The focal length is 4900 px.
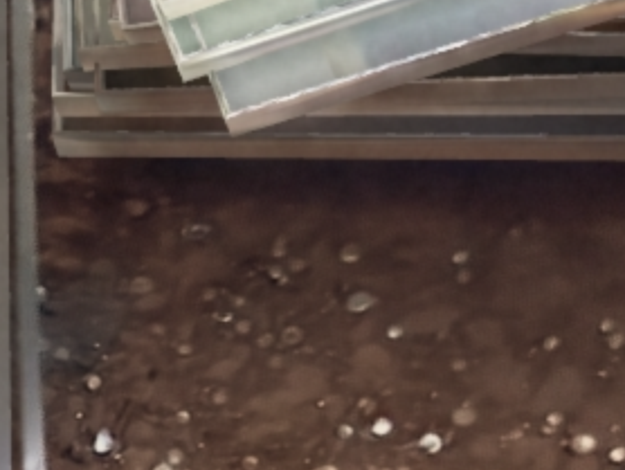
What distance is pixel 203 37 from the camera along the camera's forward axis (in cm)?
233.2

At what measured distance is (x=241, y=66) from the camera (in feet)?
7.719

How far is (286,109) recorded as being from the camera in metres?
2.325

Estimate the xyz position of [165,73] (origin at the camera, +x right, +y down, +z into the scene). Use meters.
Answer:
(-0.076, -0.084, 2.531)

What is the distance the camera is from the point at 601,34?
2.462 m

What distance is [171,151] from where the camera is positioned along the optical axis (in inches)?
101.32

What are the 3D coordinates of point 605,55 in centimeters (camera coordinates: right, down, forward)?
(14.9, -9.1, 248.7)

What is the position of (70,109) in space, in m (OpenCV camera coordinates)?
(-0.126, -0.066, 2.553)

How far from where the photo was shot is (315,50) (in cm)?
235.6

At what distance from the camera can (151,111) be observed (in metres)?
2.519

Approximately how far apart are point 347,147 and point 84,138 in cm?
13.8

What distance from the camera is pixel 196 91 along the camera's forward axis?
2.495 meters

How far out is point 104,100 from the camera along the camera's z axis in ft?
8.207
